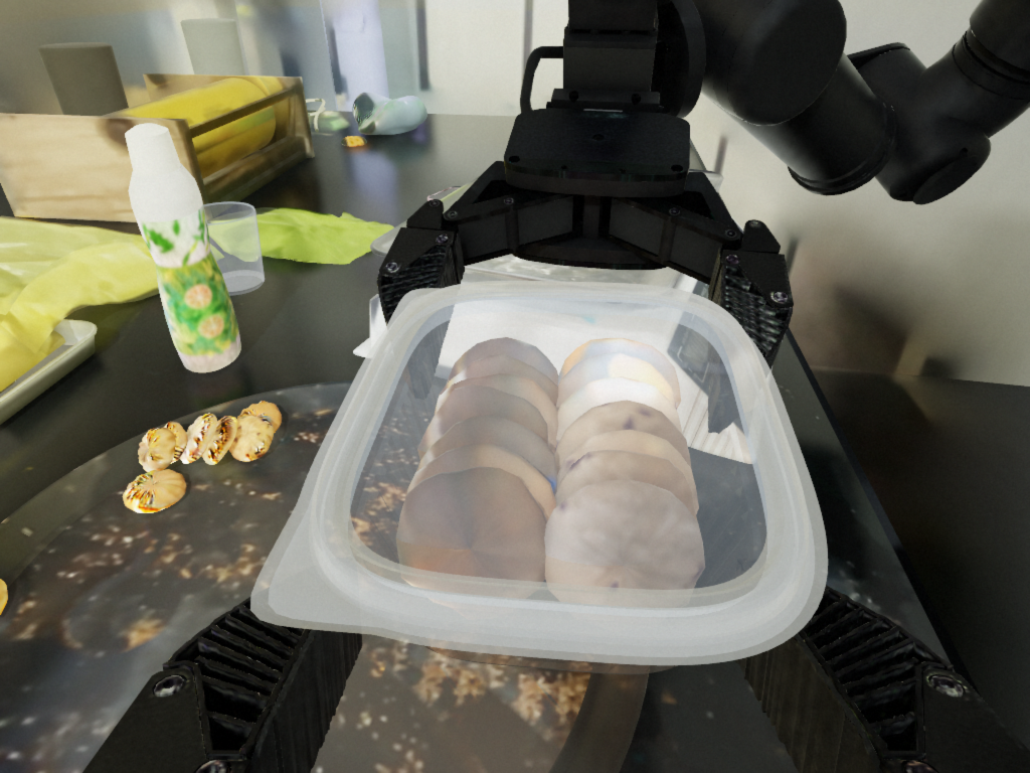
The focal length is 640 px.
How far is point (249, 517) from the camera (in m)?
0.425
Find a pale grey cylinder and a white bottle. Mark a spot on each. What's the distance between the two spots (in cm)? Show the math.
Pale grey cylinder: at (213, 42), depth ~ 135.0 cm
White bottle: at (183, 251), depth ~ 51.7 cm
Offset across the image ~ 72.1 cm
Depth offset = 135.0 - 51.7 = 83.3 cm
Total distance = sqrt(offset across the image**2 + depth offset**2) = sqrt(72.1**2 + 83.3**2) = 110.2 cm
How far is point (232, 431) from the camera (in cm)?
46.3
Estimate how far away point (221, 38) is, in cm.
135.4
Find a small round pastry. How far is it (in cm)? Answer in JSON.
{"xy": [161, 490], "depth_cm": 43.1}
